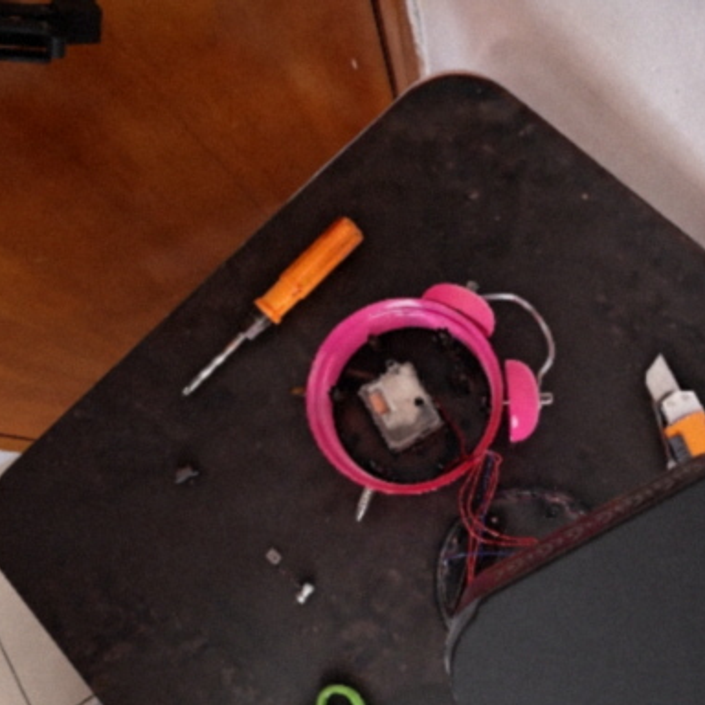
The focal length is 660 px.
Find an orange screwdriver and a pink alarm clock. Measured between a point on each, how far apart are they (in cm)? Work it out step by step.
Orange screwdriver: at (298, 279), depth ≈ 44.8 cm
Pink alarm clock: at (358, 410), depth ≈ 42.6 cm
Gap in the image plane ≈ 9.7 cm
Depth gap = 44.8 - 42.6 = 2.2 cm
Distance = √(gap in the image plane² + depth gap²) = √(9.7² + 2.2²) = 9.9 cm
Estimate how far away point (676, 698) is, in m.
0.145
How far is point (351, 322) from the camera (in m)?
0.404
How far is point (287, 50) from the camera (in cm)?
73.0
